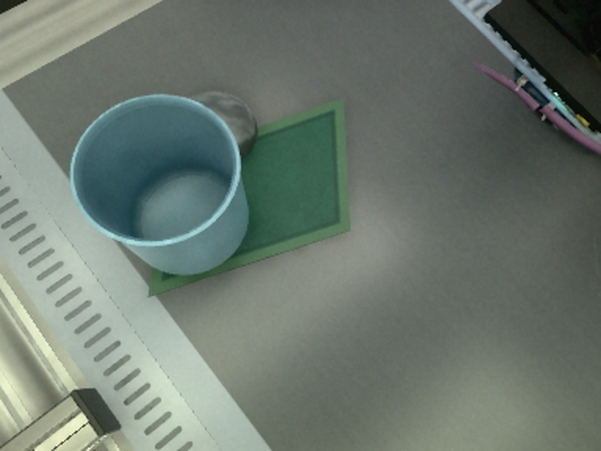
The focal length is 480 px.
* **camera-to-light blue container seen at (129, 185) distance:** 31.6 cm
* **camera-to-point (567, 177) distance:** 35.9 cm
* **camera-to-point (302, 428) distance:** 30.2 cm
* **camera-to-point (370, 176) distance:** 35.4 cm
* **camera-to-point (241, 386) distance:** 30.9 cm
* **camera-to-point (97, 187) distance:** 27.3 cm
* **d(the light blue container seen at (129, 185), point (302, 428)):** 19.0 cm
